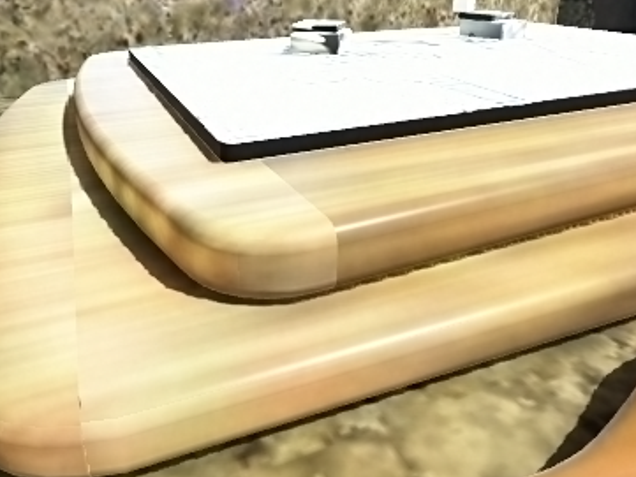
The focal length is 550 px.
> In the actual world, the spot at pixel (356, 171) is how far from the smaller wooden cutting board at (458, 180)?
0.026 m
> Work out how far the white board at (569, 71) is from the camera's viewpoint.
0.240 m
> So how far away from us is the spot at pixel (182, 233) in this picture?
0.124 m
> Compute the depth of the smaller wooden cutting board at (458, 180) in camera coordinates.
0.142 m
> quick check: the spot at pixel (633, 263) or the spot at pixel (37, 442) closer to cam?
the spot at pixel (37, 442)
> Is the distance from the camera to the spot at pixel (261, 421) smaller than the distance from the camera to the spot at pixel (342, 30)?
yep
